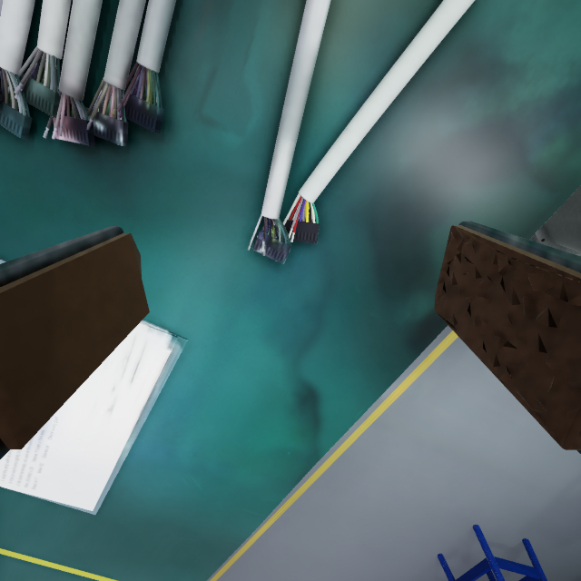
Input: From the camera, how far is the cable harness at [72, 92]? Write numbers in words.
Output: One hundred seventy-one millimetres
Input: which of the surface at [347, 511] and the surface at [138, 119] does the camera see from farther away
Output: The surface at [347, 511]
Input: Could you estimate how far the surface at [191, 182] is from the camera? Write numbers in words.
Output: Two hundred three millimetres
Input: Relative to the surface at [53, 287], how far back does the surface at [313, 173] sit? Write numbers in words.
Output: One hundred thirty-seven millimetres
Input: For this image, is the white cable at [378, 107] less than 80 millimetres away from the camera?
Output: No
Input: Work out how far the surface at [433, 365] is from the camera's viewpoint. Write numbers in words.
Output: One thousand one hundred eighty millimetres
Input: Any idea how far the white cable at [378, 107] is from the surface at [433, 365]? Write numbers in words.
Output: One thousand two hundred four millimetres
